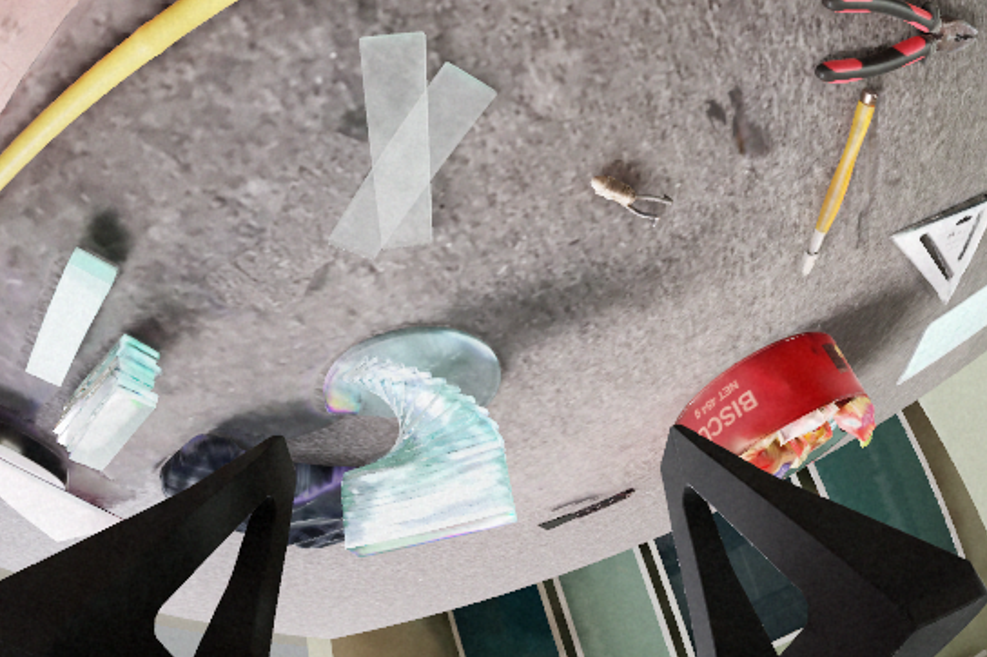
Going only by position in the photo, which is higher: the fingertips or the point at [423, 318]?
the point at [423, 318]
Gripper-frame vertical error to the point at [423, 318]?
7.7cm down
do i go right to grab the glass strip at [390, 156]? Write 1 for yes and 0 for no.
0
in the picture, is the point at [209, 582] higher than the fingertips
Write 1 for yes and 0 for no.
0
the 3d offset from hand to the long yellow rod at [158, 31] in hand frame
12.6cm to the left; 11.2cm up; 10.9cm forward
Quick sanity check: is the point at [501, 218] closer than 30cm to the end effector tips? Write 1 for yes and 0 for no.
1
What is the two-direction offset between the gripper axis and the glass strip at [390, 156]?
3.9cm to the left; 4.0cm up
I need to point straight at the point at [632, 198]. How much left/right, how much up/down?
9.3cm to the right; 1.2cm up
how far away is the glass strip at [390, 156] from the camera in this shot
23.3cm
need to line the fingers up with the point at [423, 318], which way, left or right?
left
